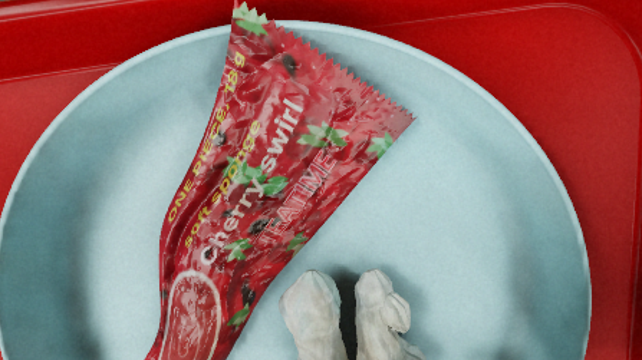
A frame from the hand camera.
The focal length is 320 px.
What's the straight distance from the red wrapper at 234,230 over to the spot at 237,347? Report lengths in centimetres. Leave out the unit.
5.3
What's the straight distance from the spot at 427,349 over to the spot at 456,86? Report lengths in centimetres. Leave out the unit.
9.5
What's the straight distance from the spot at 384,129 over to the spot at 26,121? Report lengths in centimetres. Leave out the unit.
12.1
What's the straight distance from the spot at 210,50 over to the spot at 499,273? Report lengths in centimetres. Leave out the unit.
11.9
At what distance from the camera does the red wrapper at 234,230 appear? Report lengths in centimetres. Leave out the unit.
10.2
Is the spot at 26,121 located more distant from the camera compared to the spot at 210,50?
Yes.
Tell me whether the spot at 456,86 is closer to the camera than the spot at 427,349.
Yes.
